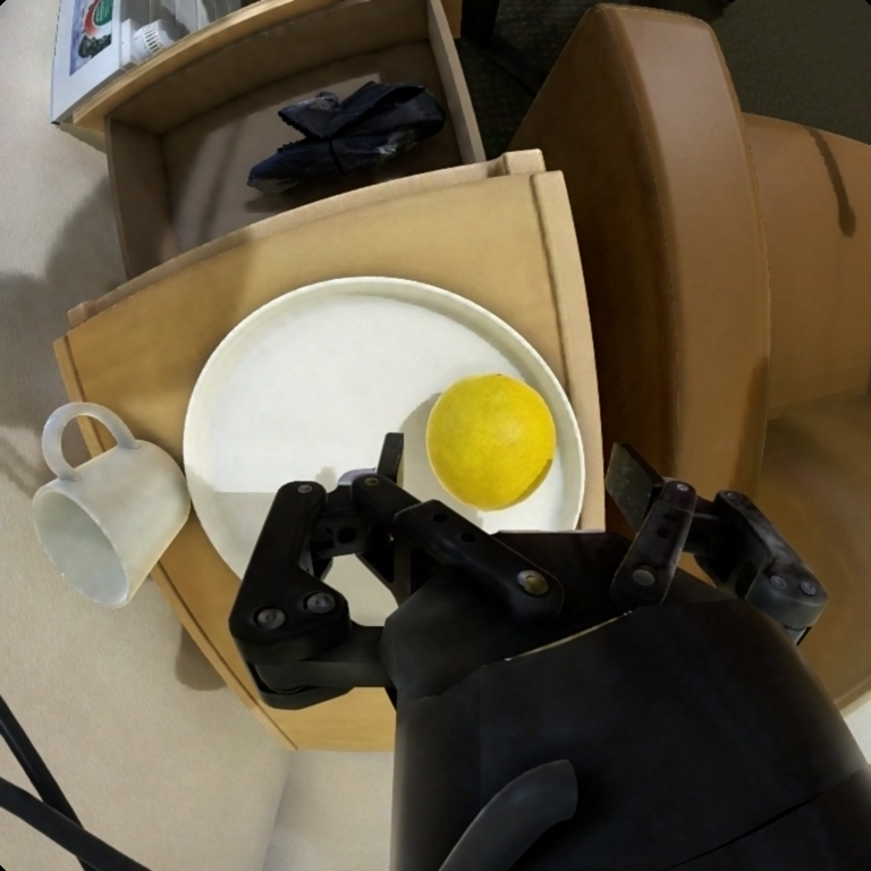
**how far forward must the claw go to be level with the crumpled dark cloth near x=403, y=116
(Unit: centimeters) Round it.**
Approximately 19 cm

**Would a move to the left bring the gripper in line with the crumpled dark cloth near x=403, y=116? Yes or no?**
Yes

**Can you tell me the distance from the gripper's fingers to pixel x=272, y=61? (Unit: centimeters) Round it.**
Approximately 42 cm

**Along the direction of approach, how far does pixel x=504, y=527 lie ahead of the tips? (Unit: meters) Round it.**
Approximately 0.07 m

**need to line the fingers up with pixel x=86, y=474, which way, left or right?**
Left

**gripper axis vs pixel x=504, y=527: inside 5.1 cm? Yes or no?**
No

